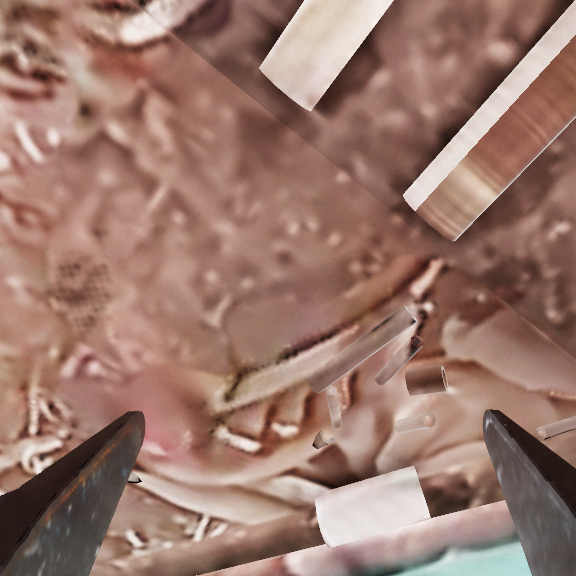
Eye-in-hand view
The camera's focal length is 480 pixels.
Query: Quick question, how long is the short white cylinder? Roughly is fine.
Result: Maybe 0.04 meters.
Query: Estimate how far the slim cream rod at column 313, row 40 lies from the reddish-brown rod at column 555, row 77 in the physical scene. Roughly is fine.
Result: They're about 0.06 meters apart.
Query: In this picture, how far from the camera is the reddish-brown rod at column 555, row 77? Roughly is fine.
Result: Roughly 0.12 meters from the viewpoint.
